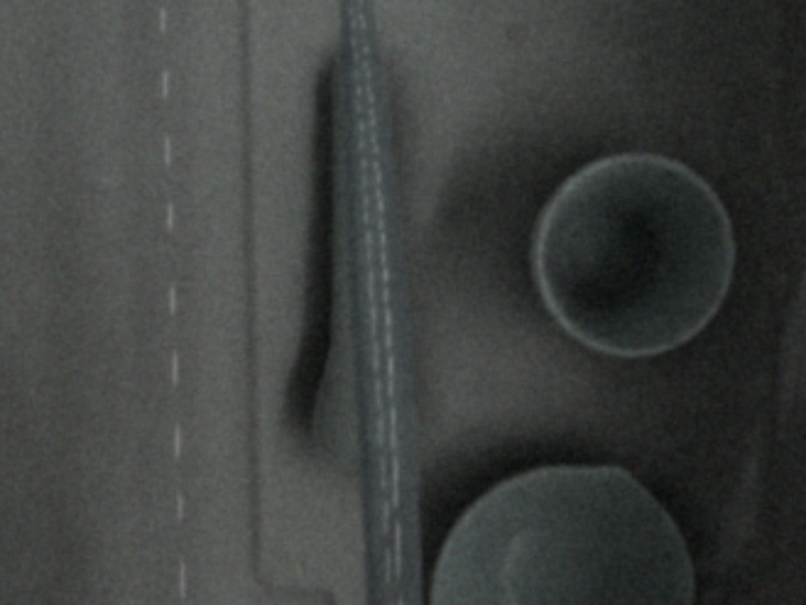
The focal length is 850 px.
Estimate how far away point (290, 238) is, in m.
0.21
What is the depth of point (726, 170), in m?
0.22
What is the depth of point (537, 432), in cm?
22.3
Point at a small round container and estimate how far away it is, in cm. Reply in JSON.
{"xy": [640, 231], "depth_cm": 21.7}
